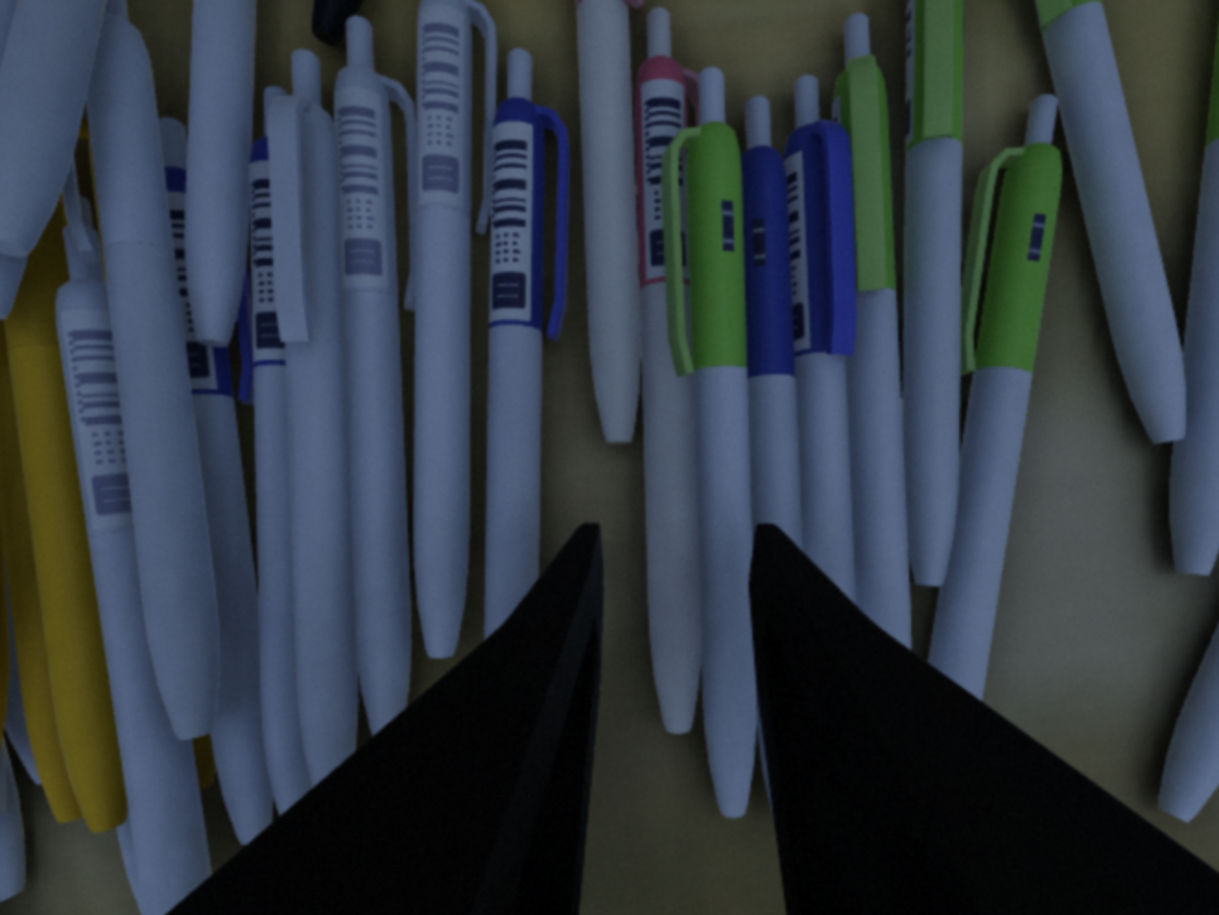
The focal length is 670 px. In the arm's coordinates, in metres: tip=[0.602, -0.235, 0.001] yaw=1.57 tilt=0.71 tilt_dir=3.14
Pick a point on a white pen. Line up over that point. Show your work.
White pen: at (664, 548)
Going straight down, the gripper lands at: (672, 545)
Offset right in the picture: about -0.002 m
Offset up in the picture: about 0.000 m
Picture right, in the arm's axes = (cos(yaw), sin(yaw)) = (cos(1.57), sin(1.57)) = (0.001, 1.000)
Picture up, in the arm's axes = (-sin(yaw), cos(yaw)) = (-1.000, 0.001)
Move = offset right * picture right + offset up * picture up = -0.002 * (0.001, 1.000) + 0.000 * (-1.000, 0.001) = (0.000, -0.002) m
New position = tip + move = (0.602, -0.235) + (0.000, -0.002) = (0.602, -0.237) m
Length of the move = sqrt(0.000^2 + (-0.002)^2) = 0.002 m
Already lined up (within 0.02 m)? 0.002 < 0.02, so yes
